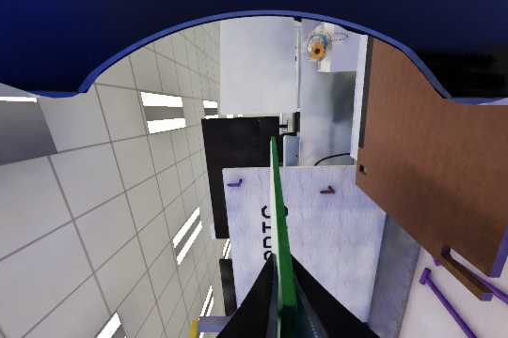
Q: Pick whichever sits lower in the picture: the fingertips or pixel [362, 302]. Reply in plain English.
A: Pixel [362, 302] is lower in the picture.
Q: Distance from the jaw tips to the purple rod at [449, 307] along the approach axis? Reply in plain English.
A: It's 0.123 m.
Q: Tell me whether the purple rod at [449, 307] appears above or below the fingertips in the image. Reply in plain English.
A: In the image, the purple rod at [449, 307] is below the fingertips.
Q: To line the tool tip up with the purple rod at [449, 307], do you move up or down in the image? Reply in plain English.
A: Down in the wrist-cam view.
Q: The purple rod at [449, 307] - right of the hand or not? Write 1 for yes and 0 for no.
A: 1
